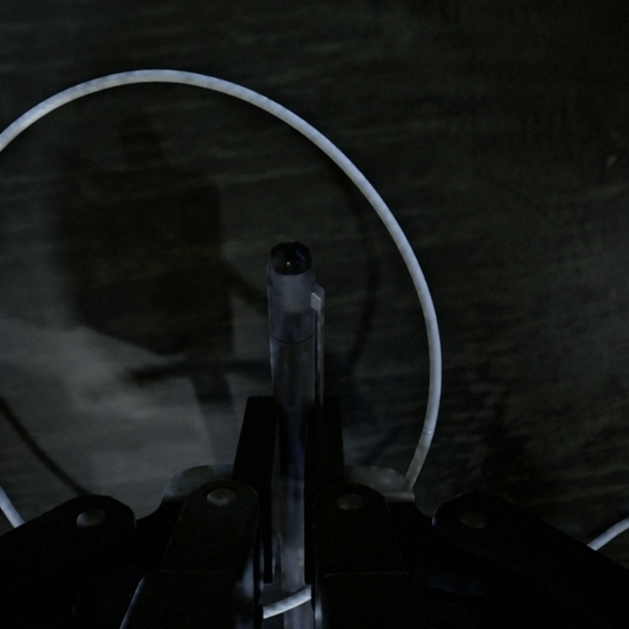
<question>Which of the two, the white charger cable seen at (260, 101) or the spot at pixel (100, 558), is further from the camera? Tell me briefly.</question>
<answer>My answer is the white charger cable seen at (260, 101).</answer>
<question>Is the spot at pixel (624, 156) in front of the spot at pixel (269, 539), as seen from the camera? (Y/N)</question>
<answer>N</answer>
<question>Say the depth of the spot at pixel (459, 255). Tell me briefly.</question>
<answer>Depth: 18.6cm.</answer>
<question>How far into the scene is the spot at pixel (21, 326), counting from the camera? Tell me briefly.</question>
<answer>Looks like 19.1cm.</answer>
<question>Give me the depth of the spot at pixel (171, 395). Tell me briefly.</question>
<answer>Maybe 19.8cm.</answer>
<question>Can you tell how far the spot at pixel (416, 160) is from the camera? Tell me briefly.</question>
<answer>17.8cm from the camera.</answer>
